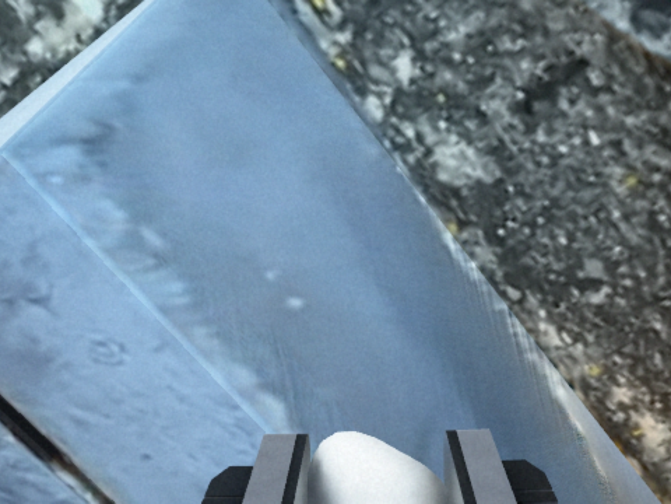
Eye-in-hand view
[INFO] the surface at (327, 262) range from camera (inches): 16
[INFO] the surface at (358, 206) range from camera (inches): 19
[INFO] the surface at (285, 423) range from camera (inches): 13
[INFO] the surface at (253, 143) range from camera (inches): 17
